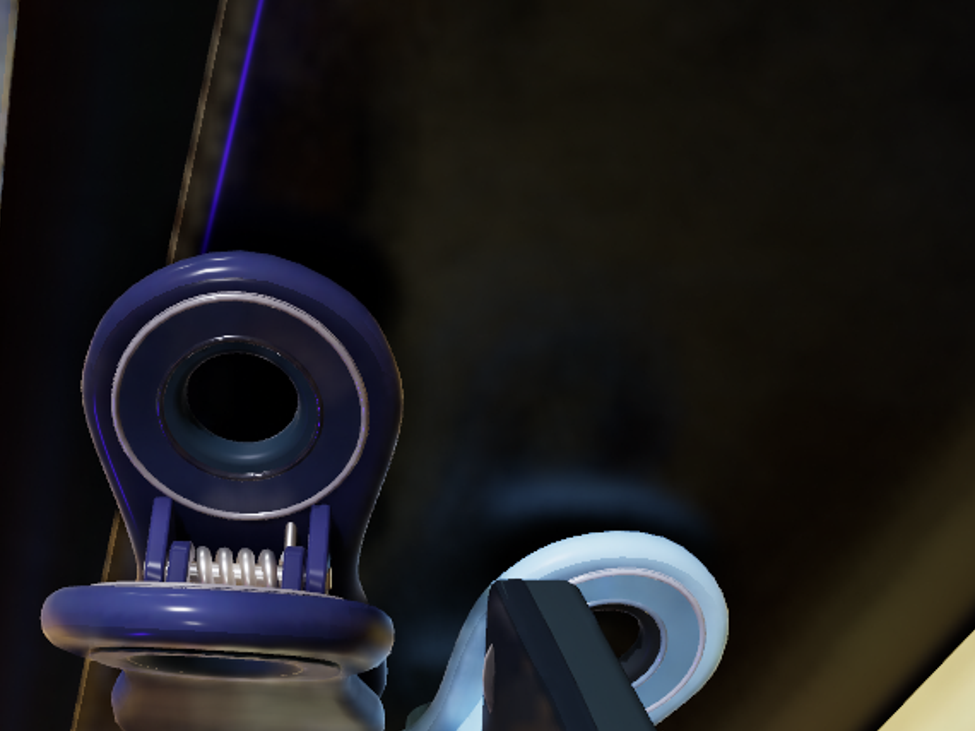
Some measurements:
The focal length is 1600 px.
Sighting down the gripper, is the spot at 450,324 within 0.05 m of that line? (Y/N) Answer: Y.
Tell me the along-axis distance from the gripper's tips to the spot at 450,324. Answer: Approximately 0.037 m.
